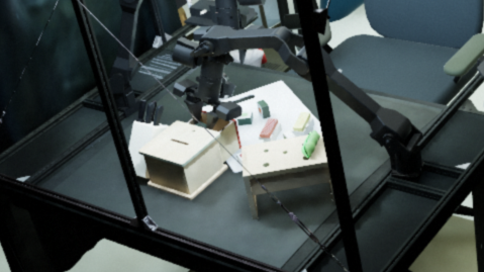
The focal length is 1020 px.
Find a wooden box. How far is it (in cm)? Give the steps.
Pixel: (179, 165)
Edges: (170, 125), (213, 180)
Apparent size = √((213 - 170)² + (180 - 125)²) = 70 px
Actual size ≈ 18.5 cm
Depth = focal length · actual size / apparent size = 1020 · 18.5 / 70 = 269.6 cm
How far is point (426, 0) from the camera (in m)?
3.271
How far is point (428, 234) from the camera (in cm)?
225.8
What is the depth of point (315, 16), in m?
1.750
